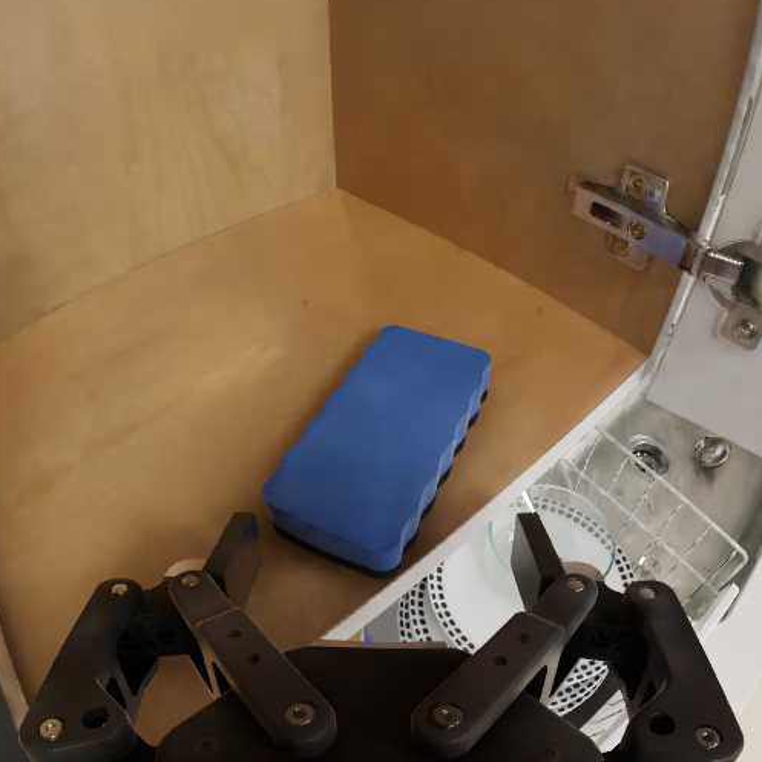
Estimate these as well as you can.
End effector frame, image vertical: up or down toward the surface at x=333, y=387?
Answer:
up
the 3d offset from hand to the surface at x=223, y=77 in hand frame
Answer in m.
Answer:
0.108 metres to the left, then 0.212 metres up, then 0.170 metres forward
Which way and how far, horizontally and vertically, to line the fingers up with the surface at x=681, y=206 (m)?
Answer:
0.132 metres to the right, then 0.120 metres up
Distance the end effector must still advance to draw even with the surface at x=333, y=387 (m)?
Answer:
about 0.070 metres
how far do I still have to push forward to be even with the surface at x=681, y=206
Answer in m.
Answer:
about 0.060 metres
